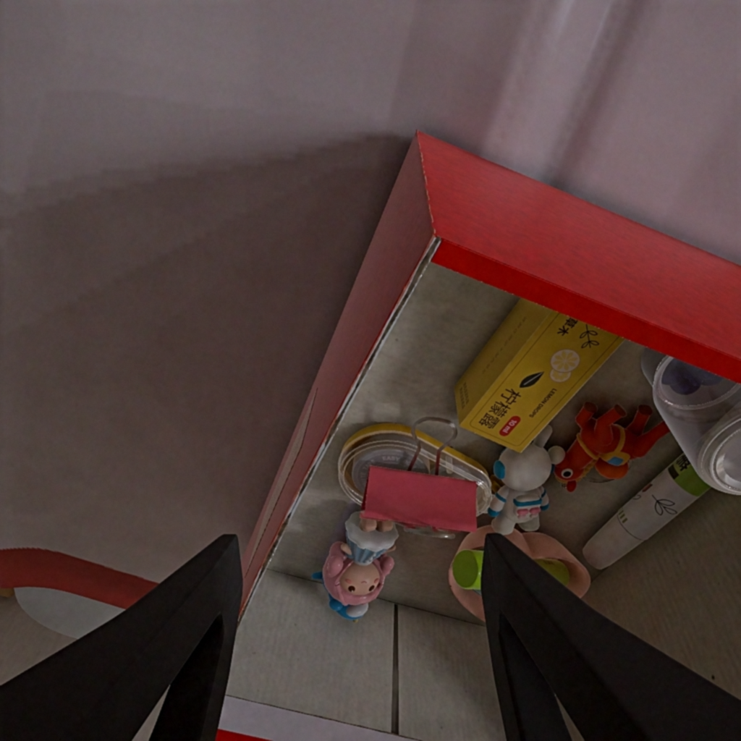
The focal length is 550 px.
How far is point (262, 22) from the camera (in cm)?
18.8
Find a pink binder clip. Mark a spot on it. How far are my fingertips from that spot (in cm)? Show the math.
Where the fingertips would meet: at (362, 557), depth ≈ 11.0 cm
Pink binder clip: at (435, 506), depth ≈ 24.4 cm
Forward = object depth − fingertip depth = 24.4 − 11.0 = 13.4 cm
Right of the fingertips ≈ 3.1 cm
Down from the fingertips ≈ 2.3 cm
Distance = √(forward² + right² + down²) = √(13.4² + 3.1² + 2.3²) = 13.9 cm
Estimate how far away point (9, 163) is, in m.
0.230
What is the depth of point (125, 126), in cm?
21.4
